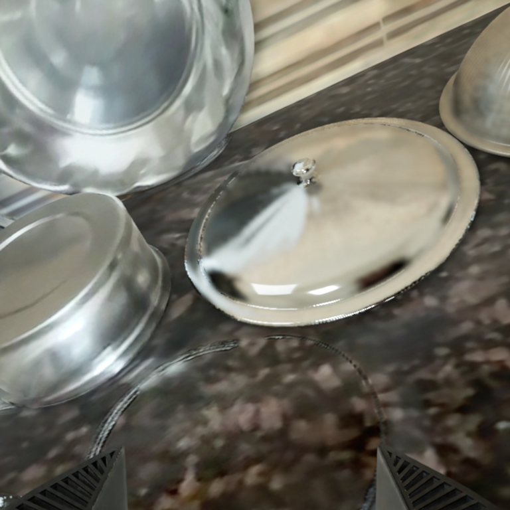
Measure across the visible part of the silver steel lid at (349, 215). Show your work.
Real size ~ 21.4 cm
Edges: (189, 280), (476, 165)
Size in pixels = sqrt((476 - 189)**2 + (280 - 165)**2) = 309 px
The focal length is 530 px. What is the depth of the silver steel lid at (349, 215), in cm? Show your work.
Depth = focal length * real size / size in pixels = 530 * 21.4 / 309 = 36.7 cm
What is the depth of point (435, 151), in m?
0.375
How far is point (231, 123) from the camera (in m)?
0.482
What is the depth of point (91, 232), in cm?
37.4
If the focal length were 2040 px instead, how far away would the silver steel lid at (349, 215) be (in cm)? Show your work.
Depth = focal length * real size / size in pixels = 2040 * 21.4 / 309 = 141.3 cm
